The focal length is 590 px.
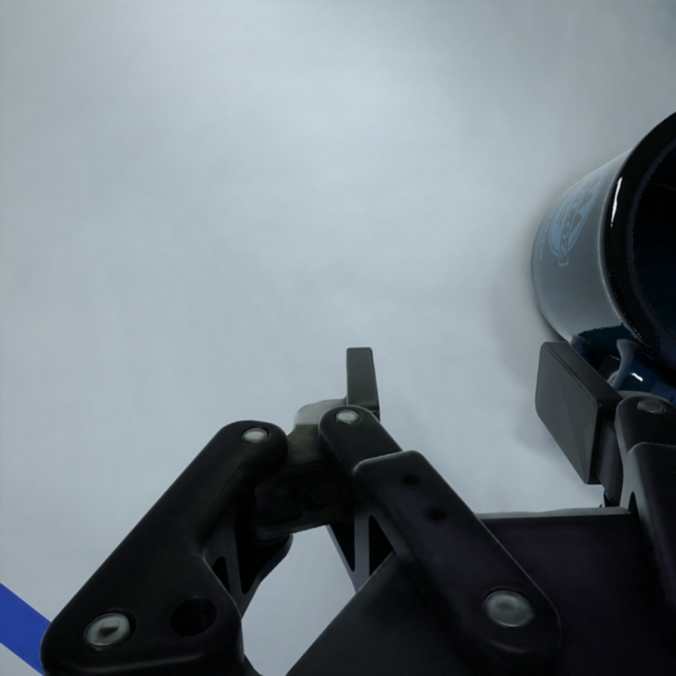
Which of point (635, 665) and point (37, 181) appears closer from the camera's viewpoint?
point (635, 665)

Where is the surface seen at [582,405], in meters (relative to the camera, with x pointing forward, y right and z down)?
(0.137, 0.056, 0.016)

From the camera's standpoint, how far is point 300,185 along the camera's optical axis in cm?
29.2

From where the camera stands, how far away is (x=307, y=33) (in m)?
0.29

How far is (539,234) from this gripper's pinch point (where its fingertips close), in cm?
14.4

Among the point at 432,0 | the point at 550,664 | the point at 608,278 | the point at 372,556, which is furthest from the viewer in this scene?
the point at 432,0

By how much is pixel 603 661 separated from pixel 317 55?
0.28 meters

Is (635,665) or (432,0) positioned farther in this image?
(432,0)

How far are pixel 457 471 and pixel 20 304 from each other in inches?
9.12

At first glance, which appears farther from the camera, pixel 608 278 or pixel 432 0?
pixel 432 0

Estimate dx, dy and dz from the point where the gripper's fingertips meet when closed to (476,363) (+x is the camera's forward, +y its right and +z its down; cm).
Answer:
(12.6, 3.6, 0.2)

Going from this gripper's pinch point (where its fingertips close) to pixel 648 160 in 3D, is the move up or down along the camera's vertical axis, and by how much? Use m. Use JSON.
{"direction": "up", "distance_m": 0.070}

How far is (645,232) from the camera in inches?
11.03

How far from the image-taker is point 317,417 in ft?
0.43

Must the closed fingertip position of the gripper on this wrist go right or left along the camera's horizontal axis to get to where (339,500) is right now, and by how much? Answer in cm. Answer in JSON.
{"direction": "left", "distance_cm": 3.2}

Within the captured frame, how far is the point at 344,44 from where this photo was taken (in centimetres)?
29.0

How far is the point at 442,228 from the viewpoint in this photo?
0.962 feet

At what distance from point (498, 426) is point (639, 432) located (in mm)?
188

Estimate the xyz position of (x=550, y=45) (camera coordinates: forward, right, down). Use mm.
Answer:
(291, 104, -143)

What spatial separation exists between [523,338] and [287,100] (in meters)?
0.17

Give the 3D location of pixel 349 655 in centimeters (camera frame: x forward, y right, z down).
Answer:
(7.2, 0.1, 3.8)

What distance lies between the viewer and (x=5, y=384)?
0.29m

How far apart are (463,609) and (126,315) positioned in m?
0.26

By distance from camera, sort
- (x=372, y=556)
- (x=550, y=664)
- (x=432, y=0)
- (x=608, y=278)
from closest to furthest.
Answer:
(x=550, y=664) < (x=372, y=556) < (x=608, y=278) < (x=432, y=0)

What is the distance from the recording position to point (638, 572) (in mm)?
83

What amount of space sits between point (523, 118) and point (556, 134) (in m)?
0.02

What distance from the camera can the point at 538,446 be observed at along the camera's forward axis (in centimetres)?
29.7
